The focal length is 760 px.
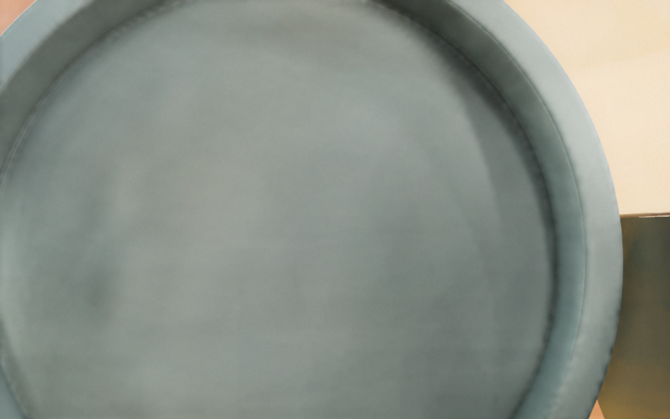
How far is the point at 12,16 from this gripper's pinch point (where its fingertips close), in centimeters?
7.6

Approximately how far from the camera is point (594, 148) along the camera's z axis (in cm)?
7.2

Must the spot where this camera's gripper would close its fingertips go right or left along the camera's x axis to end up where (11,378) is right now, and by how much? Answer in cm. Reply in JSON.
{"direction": "left", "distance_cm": 2.5}

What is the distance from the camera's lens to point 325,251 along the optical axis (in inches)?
3.06

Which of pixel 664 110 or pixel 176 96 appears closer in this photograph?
pixel 176 96

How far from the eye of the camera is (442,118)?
0.080m

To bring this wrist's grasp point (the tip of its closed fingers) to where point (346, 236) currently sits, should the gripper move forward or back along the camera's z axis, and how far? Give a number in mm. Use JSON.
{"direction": "back", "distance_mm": 19}

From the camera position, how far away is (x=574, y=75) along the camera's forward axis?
135 millimetres

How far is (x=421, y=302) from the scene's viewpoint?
0.077 metres

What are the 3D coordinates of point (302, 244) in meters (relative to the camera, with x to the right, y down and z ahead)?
(-0.003, 0.004, 0.078)

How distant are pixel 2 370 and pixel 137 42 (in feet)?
0.120

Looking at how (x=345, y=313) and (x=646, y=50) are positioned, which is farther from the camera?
(x=646, y=50)

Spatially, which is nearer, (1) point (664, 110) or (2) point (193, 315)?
(2) point (193, 315)

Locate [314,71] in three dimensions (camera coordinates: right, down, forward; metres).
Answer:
(-0.002, -0.015, 0.081)

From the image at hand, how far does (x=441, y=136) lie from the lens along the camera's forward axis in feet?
0.261

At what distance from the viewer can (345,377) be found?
0.076m

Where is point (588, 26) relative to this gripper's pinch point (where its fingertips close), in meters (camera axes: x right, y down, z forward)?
(0.053, -0.038, 0.039)

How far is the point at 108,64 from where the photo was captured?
0.081 metres

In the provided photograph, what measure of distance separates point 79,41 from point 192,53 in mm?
11

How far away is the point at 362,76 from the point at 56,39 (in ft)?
0.102

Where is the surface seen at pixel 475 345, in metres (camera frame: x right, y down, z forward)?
(0.014, 0.014, 0.076)

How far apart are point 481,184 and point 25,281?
4.8 cm

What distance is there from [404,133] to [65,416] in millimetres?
45

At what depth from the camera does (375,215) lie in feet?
0.257

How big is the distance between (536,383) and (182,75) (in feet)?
0.158
